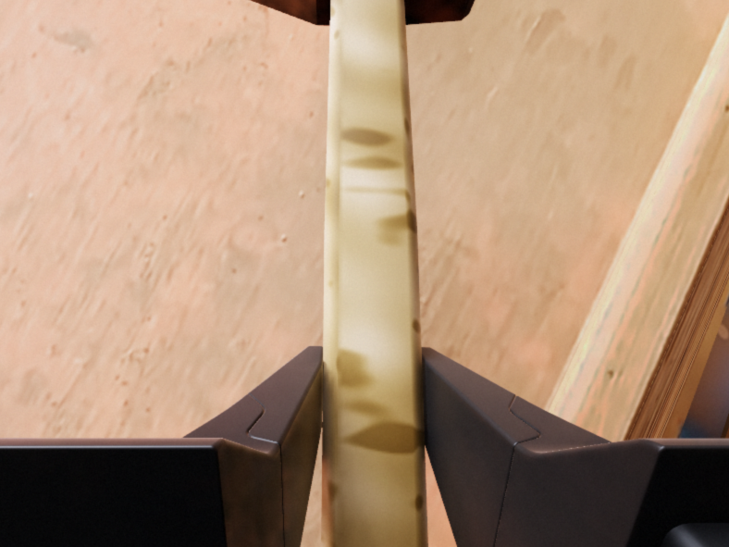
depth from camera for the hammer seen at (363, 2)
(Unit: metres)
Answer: 0.112 m
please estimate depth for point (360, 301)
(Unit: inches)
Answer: 3.8 in
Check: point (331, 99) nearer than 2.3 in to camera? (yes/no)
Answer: no
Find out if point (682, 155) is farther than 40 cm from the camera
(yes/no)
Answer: no
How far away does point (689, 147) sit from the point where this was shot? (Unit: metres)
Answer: 0.215 m
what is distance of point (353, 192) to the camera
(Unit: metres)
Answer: 0.100 m
